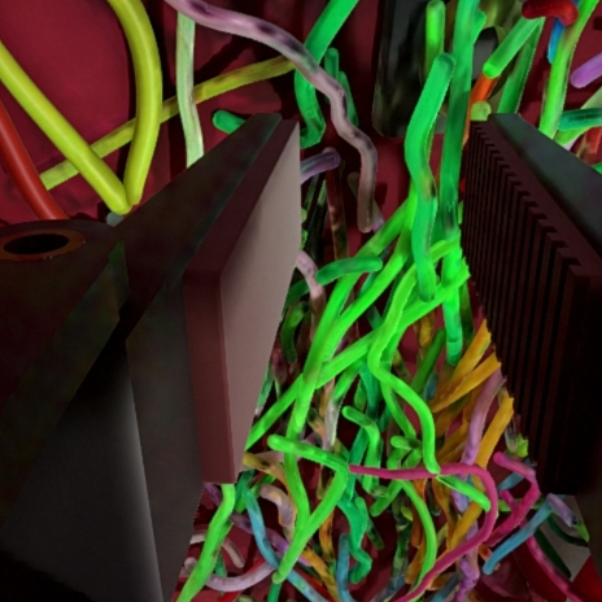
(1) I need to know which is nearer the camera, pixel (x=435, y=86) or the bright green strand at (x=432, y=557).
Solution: pixel (x=435, y=86)
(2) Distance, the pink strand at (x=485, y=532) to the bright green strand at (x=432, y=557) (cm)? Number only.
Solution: 3.5
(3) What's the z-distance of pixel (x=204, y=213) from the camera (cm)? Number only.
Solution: 6.9
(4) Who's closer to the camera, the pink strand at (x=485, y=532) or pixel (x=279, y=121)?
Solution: pixel (x=279, y=121)
